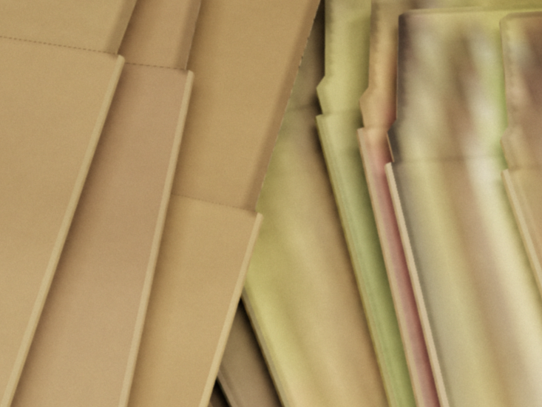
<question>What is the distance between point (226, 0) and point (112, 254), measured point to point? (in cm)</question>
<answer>Around 8.2 centimeters.</answer>
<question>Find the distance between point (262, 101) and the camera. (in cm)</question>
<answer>Around 26.0 centimeters.</answer>
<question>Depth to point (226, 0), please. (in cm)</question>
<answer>Around 28.0 centimeters.</answer>
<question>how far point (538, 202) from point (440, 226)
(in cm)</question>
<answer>Around 2.2 centimeters.</answer>
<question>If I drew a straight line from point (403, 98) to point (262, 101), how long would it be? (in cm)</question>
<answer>Around 3.7 centimeters.</answer>
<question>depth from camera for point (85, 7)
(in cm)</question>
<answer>Around 26.3 centimeters.</answer>
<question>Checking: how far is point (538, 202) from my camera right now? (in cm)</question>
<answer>Around 25.4 centimeters.</answer>
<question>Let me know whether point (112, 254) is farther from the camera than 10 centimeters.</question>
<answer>Yes.</answer>
